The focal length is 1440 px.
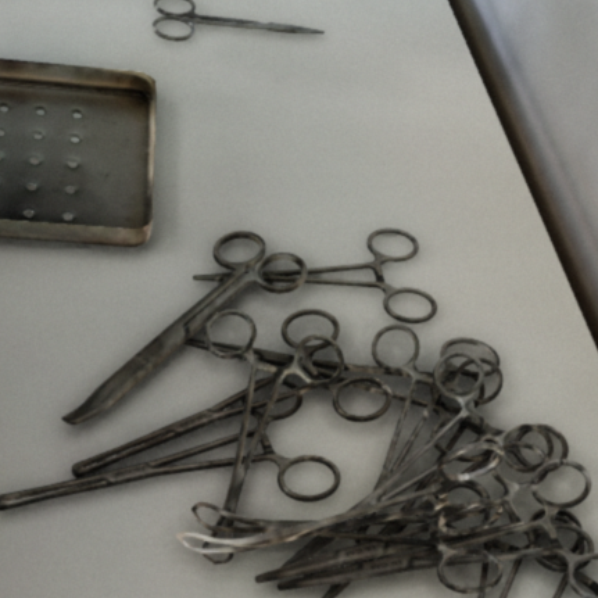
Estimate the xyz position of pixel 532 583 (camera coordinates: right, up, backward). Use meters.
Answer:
(0.104, -0.127, -0.638)

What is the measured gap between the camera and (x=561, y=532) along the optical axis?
0.659 metres

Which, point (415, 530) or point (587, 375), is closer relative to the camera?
point (415, 530)

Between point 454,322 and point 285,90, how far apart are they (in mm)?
190

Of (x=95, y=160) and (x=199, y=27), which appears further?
(x=199, y=27)

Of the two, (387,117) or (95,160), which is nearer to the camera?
(95,160)

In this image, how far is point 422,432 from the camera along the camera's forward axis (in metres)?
0.686

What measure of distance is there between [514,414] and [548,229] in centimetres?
19.7

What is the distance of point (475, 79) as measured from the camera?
87.5cm

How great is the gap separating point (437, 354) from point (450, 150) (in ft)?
0.514

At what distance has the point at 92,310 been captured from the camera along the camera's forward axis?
705mm

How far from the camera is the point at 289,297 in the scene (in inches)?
28.78

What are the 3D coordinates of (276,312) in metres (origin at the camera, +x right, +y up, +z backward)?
(-0.011, -0.007, -0.723)

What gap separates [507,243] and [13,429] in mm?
290

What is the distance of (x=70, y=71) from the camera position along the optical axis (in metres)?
0.803

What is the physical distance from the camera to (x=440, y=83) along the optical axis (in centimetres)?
86.7

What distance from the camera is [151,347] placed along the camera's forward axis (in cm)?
68.6

